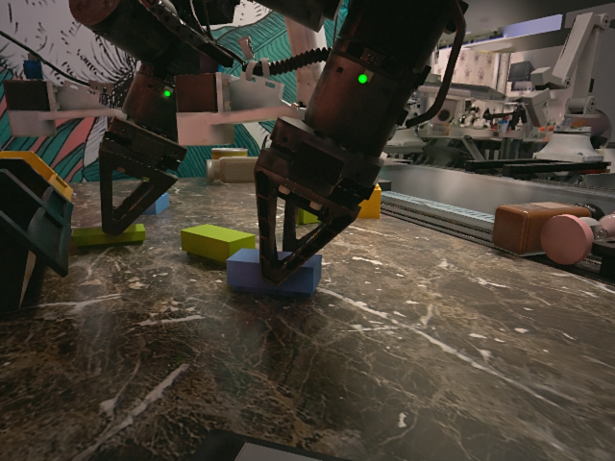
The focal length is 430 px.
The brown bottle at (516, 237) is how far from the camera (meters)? 0.400 m
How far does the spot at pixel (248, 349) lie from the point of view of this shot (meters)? 0.233 m
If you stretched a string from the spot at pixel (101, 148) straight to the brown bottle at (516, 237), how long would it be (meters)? 0.377 m
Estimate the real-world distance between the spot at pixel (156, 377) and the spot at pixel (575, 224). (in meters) 0.349 m
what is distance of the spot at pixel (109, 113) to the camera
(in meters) 0.372 m
